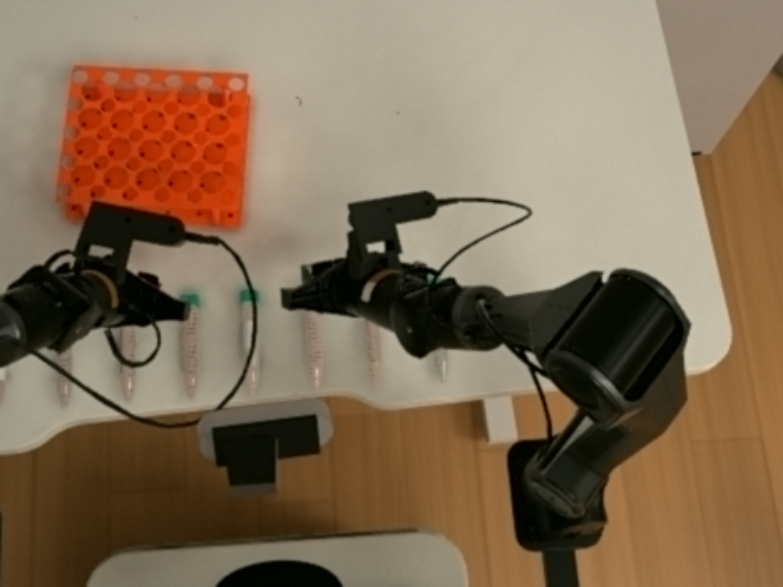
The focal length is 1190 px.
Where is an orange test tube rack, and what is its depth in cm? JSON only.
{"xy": [196, 106], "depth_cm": 136.9}
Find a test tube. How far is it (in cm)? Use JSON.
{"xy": [193, 353], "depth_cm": 131.1}
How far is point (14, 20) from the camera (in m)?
1.461
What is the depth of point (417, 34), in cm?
147.9
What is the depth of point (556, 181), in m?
1.419
